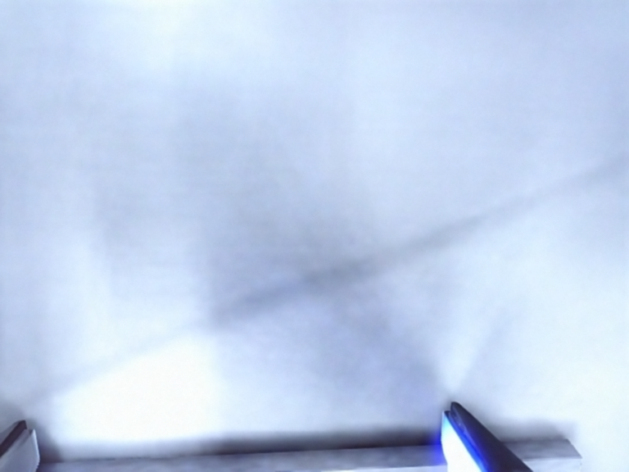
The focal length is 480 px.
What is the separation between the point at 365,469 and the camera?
0.331ft

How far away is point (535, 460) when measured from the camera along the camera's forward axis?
0.339ft

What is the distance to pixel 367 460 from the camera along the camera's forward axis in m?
0.103

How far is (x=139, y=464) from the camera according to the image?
0.102 meters

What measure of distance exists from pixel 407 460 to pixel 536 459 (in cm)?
2.8

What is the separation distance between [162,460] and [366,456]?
0.143 ft

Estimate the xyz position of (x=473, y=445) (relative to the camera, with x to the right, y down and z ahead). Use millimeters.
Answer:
(30, 40, 91)

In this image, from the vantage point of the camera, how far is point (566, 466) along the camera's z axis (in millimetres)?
104

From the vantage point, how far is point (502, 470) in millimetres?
84

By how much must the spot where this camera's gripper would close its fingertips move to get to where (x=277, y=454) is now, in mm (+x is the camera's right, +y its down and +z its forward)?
(9, 6, 2)

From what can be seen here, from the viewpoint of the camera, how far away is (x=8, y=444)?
0.091 metres

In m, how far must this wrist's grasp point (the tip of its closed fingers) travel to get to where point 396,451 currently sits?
0.036

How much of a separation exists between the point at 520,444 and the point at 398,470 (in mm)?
29

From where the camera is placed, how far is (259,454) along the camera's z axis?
0.343ft

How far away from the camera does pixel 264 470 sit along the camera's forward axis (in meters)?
0.100

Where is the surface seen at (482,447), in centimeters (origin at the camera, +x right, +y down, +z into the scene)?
(3.1, 3.9, 9.0)

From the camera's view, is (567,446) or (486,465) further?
(567,446)

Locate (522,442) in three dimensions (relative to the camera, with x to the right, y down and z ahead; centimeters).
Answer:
(4.6, 4.6, 10.8)

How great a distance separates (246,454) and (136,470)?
0.074 ft

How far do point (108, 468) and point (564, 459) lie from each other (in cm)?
9.7

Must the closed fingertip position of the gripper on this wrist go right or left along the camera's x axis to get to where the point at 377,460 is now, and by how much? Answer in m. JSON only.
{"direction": "right", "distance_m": 0.031}
